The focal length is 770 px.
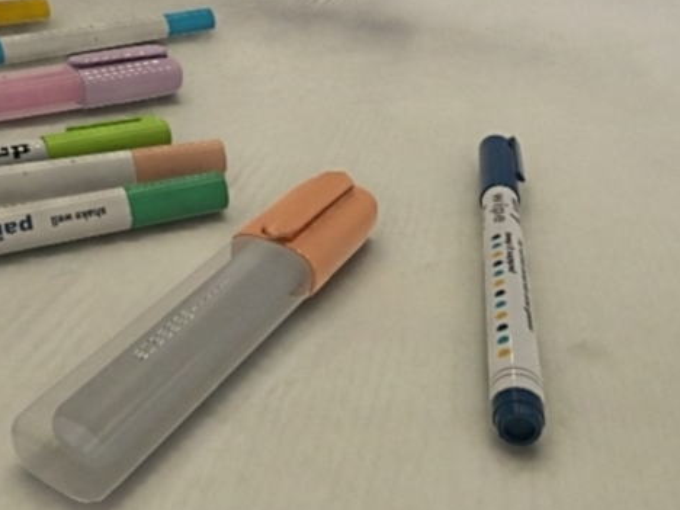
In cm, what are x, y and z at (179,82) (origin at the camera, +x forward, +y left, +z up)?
(30.7, 6.6, 7.2)

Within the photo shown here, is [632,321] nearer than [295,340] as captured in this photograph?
No

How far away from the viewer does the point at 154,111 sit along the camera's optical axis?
0.985 feet

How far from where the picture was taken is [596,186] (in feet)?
0.936

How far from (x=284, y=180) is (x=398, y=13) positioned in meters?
0.264

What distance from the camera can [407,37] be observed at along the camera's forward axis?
0.436m

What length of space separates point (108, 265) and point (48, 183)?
38mm

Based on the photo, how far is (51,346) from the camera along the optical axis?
176mm

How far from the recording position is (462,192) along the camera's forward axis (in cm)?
26.9

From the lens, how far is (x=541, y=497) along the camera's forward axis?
0.158m

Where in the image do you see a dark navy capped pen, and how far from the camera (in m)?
[507, 379], 0.170 m

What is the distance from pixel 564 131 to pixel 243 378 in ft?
0.690

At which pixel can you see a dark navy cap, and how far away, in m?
[494,166], 0.259 m

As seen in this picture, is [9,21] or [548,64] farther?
[548,64]

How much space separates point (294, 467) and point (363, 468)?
1.4cm

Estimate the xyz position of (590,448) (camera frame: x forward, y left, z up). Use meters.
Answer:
(0.172, -0.052, -0.039)

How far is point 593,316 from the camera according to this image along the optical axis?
0.701 ft

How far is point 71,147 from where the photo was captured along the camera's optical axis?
24.0 cm

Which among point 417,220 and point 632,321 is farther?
point 417,220

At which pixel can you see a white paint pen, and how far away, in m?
[9, 228], 0.198 m
